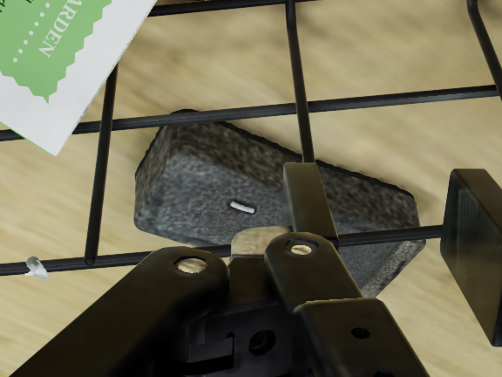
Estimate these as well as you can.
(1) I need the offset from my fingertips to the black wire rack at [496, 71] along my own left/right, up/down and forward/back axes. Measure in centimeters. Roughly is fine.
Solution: 5 cm right, 0 cm up, 10 cm forward
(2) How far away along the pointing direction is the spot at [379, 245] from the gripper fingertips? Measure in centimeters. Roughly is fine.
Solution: About 15 cm
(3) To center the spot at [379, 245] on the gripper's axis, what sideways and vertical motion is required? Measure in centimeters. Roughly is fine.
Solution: 3 cm right, 9 cm down
